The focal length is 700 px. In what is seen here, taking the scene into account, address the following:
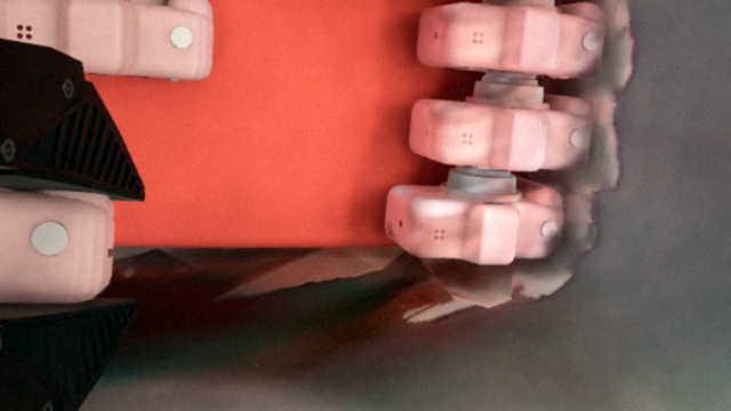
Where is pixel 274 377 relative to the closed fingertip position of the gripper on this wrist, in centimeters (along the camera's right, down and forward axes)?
(4.4, 5.3, 6.5)

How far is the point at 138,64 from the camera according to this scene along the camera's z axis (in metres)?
0.27

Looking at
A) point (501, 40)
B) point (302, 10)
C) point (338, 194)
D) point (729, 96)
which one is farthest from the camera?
point (338, 194)

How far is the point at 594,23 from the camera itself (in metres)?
0.33

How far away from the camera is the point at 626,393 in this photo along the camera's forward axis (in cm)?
27.5

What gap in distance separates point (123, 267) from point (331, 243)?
0.10 metres

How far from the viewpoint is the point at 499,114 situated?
31.8cm

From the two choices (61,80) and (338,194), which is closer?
(61,80)

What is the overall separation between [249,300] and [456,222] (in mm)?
102

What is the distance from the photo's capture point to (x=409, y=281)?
362mm

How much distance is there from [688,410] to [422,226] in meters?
0.13

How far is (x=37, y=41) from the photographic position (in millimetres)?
263

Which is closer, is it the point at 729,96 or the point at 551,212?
the point at 729,96

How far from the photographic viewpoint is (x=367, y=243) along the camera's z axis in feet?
1.23

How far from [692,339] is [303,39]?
21.8 centimetres

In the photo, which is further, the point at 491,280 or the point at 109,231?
the point at 491,280

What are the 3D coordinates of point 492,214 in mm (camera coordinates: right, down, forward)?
(58, 4, 319)

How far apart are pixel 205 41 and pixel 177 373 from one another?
131 mm

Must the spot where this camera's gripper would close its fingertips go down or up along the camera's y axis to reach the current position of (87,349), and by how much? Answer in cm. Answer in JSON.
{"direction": "down", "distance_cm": 2.3}

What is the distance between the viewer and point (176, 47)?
0.28 metres

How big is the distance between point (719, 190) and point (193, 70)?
0.22m

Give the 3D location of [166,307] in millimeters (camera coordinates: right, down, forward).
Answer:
(-87, 45, 307)

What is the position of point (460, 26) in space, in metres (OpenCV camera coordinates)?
(0.042, -0.079, 0.310)

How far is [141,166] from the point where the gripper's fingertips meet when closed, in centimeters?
13.5

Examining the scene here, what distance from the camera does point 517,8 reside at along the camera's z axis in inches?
12.16

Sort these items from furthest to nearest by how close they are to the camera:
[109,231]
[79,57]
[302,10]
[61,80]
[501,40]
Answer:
[302,10] → [501,40] → [79,57] → [109,231] → [61,80]

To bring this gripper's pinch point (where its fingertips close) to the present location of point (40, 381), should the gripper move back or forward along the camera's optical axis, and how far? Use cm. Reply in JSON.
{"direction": "back", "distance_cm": 5.3}
